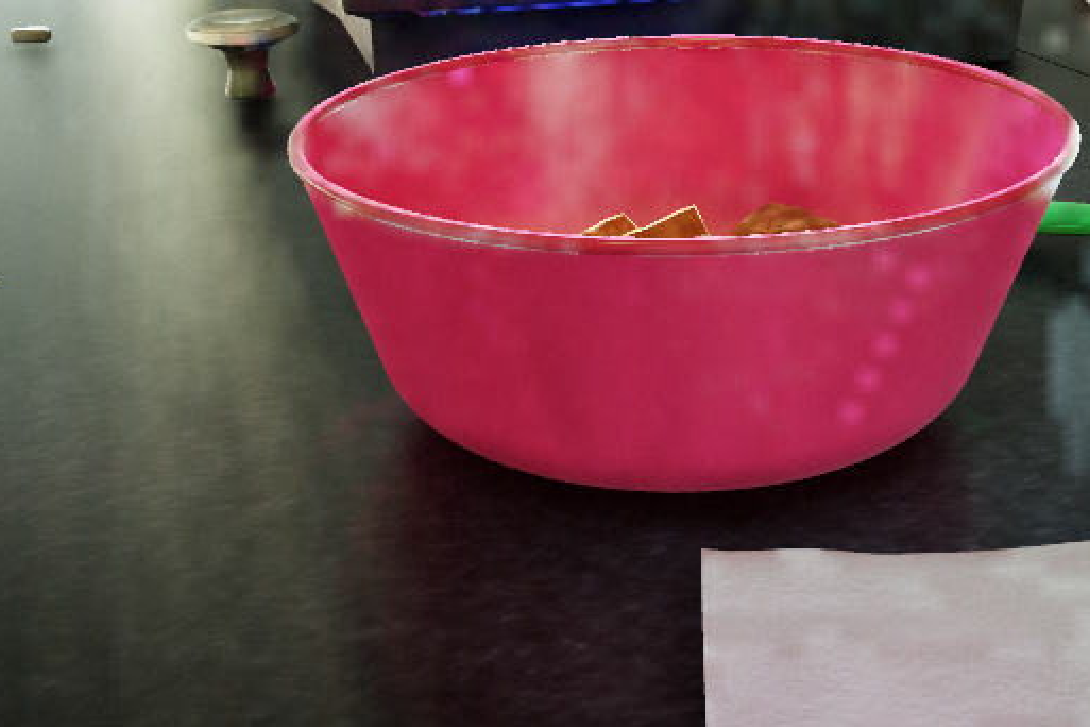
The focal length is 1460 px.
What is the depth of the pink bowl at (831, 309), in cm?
20.1
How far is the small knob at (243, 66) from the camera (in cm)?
41.7
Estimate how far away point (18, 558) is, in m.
0.207
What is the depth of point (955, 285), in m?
0.193
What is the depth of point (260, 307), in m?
0.290
